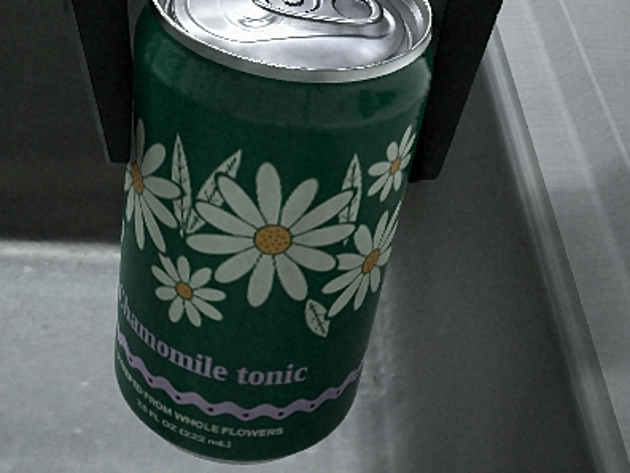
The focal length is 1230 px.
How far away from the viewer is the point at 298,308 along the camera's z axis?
0.790 feet

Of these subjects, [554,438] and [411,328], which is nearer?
[554,438]

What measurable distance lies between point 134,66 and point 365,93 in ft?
0.150

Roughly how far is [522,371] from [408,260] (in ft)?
0.544

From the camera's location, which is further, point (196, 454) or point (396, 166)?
point (196, 454)

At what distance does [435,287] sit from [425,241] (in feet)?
0.104

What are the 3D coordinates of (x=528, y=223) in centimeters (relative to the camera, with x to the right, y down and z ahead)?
(5.4, -0.3, 31.1)

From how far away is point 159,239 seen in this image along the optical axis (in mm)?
238

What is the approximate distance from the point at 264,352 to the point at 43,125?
10.29 inches

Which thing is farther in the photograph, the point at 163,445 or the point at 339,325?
the point at 163,445

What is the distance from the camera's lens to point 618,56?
370 mm

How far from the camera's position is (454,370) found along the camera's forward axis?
376mm

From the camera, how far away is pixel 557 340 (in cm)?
27.5

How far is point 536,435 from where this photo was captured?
28.1 cm

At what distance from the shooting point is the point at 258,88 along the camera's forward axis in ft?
0.693

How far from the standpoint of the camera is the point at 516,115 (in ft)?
1.155

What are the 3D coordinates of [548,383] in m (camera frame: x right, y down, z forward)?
(0.052, 0.033, 0.276)
